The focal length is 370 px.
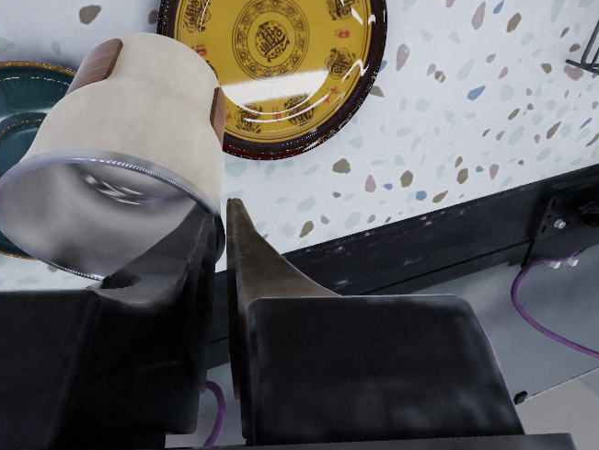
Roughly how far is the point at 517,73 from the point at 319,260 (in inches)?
10.04

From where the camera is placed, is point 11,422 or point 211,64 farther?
point 211,64

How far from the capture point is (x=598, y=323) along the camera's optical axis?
0.751 m

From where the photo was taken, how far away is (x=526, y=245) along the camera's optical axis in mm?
517

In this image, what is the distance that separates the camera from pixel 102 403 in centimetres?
3.3

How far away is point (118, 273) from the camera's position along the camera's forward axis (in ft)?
0.238

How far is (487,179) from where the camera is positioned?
1.401 ft

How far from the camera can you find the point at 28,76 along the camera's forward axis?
0.198 meters

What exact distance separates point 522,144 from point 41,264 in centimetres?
47.4

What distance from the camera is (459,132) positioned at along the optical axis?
0.373m

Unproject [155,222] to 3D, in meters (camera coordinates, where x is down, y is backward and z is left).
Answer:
(-0.002, -0.169, 0.069)

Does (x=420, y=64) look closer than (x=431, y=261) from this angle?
Yes

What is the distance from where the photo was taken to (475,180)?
420 mm

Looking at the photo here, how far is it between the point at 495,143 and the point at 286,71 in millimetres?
252

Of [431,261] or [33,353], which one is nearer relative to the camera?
[33,353]

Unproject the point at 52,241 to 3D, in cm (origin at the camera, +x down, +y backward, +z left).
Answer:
(0.6, -13.8, 9.9)

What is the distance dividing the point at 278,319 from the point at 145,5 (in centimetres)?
24.9
